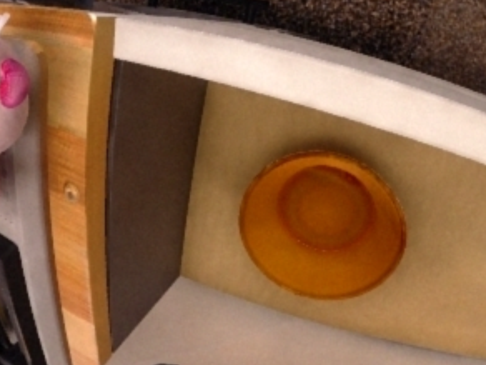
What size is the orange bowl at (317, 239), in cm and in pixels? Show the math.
True span ≈ 8.0 cm
Edges: (248, 188), (399, 264)
Apparent span = √((399 − 248)² + (264 − 188)²) = 169 px
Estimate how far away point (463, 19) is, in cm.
50.0
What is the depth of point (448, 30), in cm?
51.4
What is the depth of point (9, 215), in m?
0.119
